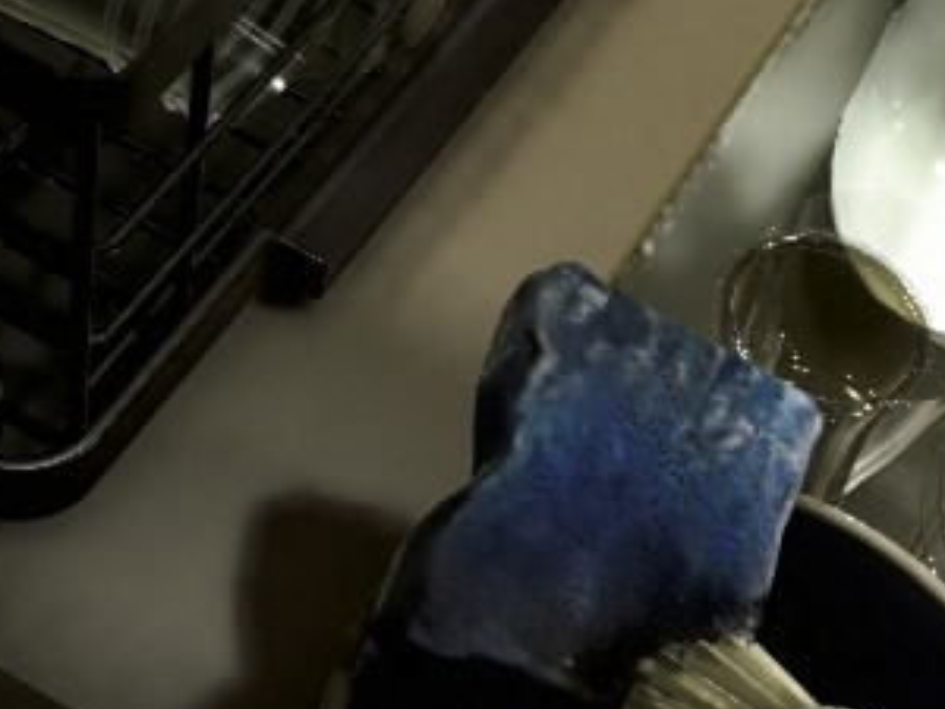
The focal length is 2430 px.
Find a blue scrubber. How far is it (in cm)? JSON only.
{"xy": [615, 543], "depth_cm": 41.6}
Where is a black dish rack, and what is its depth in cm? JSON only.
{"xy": [152, 241], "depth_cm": 51.2}
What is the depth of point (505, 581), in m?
0.406
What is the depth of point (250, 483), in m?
0.483
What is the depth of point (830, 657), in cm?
46.6
